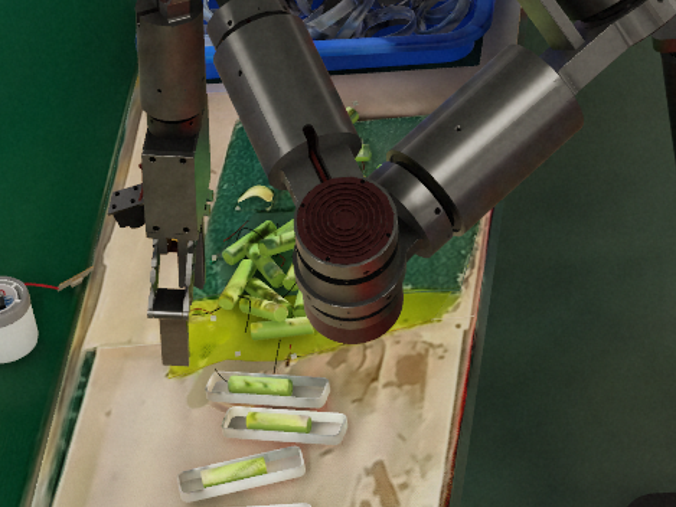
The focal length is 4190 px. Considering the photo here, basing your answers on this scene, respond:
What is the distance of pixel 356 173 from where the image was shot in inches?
117.40

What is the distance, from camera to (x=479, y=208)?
303.0cm

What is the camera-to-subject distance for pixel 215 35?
3.033m

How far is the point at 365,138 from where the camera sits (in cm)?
368.6

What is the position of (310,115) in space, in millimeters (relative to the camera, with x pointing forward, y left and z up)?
(2974, 19, 98)

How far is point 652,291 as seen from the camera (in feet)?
15.105

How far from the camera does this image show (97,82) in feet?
12.594

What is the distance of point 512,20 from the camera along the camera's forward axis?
379.4cm

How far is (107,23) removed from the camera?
391.1 cm

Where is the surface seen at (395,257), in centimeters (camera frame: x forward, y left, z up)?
(298.9, -4.1, -0.3)

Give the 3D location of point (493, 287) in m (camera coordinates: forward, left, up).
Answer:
(4.654, -0.173, -0.038)

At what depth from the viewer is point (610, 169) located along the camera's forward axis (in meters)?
4.788

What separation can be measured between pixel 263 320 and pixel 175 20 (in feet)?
1.625
